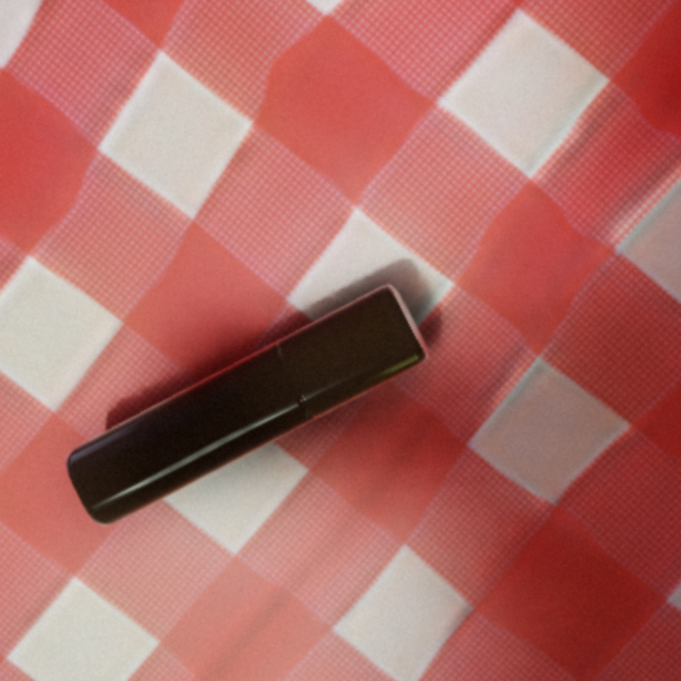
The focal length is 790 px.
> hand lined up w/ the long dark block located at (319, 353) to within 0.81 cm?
No.
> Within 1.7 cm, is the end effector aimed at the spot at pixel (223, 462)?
No.
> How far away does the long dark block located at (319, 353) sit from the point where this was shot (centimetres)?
About 15.3 cm.
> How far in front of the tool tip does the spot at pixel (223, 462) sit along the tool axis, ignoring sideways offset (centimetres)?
About 4.4 cm.
